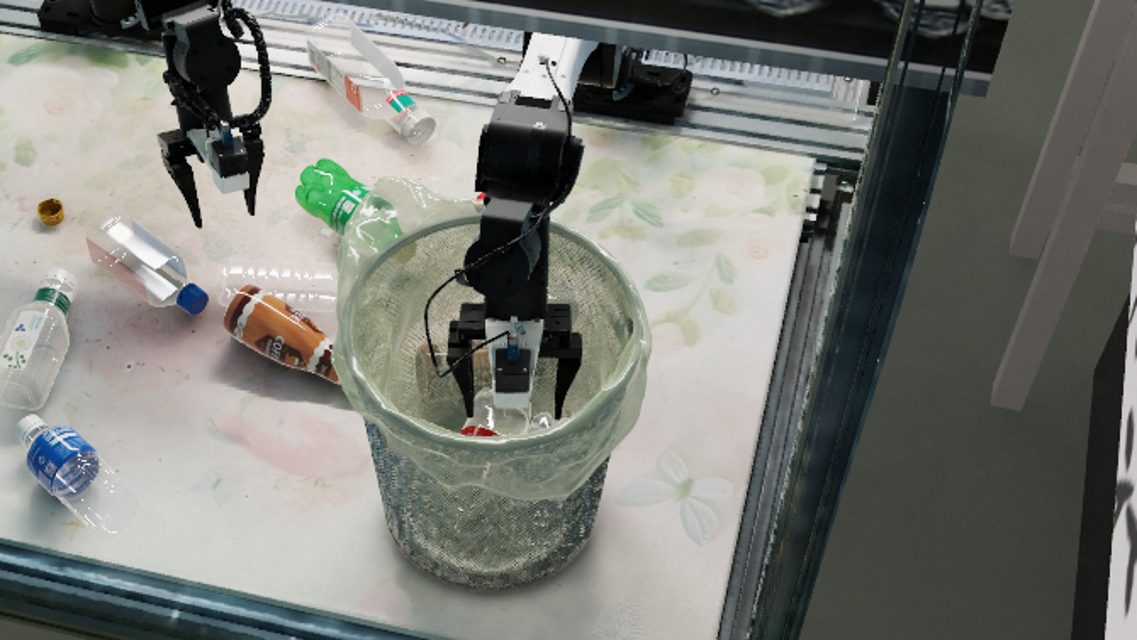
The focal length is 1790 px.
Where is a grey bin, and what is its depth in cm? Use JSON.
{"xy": [386, 471], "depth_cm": 165.2}
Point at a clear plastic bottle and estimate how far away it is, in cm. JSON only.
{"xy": [117, 508], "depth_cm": 179.6}
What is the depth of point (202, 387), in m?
1.915
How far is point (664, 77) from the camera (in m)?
2.082
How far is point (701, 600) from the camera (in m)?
1.721
